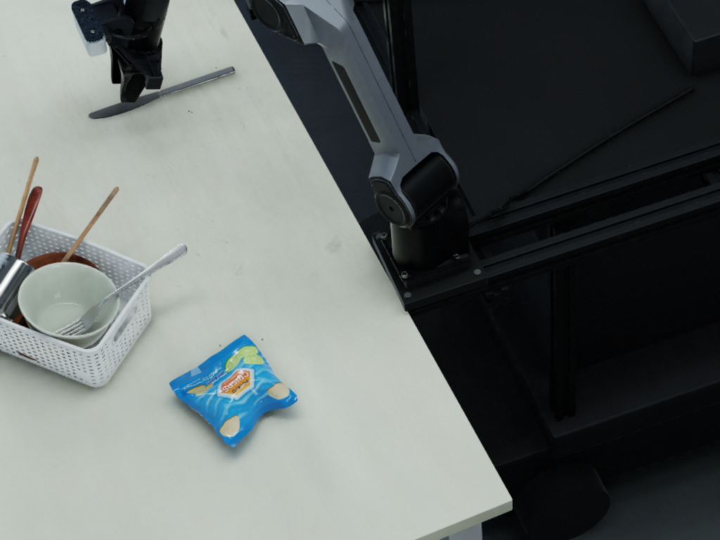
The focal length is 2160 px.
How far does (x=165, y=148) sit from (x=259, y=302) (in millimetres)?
303

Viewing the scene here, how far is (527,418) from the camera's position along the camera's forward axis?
129.07 inches

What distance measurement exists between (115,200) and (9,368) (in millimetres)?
292

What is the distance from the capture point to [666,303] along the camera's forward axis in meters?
3.207

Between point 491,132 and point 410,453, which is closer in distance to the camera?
point 410,453

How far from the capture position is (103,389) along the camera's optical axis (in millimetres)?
2682

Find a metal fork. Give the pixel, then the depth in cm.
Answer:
[178, 253], 267.1 cm

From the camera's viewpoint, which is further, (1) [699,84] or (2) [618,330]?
(2) [618,330]

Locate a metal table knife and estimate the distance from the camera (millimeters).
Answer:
(174, 89), 2986 millimeters

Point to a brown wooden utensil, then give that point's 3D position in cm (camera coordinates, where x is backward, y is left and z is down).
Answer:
(108,200), at (-270.9, 31.6, -8.7)

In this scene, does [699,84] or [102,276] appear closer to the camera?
[102,276]

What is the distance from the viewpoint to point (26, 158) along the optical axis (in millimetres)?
2932

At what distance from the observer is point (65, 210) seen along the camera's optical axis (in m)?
2.869

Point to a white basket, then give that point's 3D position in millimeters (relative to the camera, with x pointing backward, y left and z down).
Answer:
[123,338], at (-2678, 294, 85)

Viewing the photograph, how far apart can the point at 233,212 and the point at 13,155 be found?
33.0 cm

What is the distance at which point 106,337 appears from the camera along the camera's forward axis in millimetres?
2618

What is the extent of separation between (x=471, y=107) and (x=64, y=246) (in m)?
0.587

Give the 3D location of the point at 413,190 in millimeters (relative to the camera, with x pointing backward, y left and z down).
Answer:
(-2598, -64, -95)

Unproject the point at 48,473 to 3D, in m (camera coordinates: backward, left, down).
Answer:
(-2.610, 0.377, 0.246)

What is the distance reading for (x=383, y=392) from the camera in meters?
2.648

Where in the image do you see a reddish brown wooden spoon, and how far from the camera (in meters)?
(25, 223), 2.733 meters

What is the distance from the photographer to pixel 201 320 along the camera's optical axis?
273.7 centimetres
